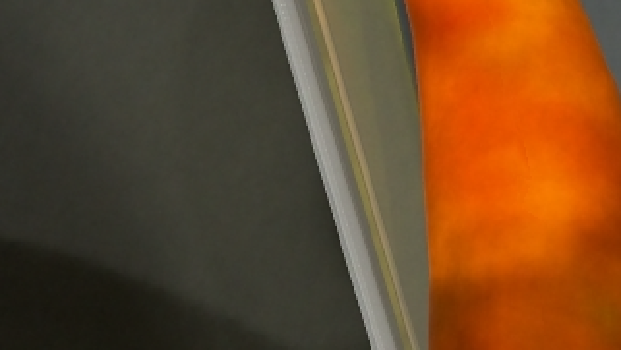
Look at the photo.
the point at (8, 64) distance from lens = 23.1 cm
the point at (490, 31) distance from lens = 17.9 cm
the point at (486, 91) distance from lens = 17.7 cm
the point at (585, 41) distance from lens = 18.1 cm
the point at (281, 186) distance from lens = 23.7 cm
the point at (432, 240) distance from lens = 17.8 cm
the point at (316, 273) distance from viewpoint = 24.0 cm
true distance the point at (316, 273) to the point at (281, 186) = 1.3 cm
